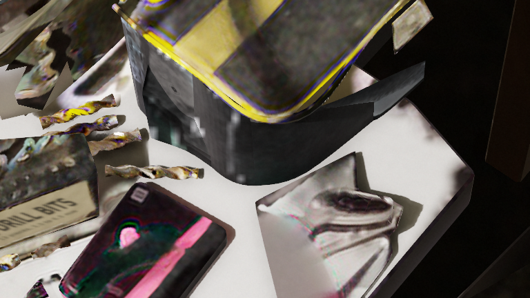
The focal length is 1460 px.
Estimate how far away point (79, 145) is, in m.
0.828
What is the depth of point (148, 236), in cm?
85.1
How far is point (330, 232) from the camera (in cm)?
85.1
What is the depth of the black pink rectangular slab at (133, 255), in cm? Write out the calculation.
Actual size ~ 6.7 cm
Edge pixels: (98, 229), (187, 295)
Apparent size = sqrt((187 - 98)**2 + (295 - 229)**2) = 111 px
Depth = focal length * actual size / apparent size = 1460 * 6.7 / 111 = 88.1 cm
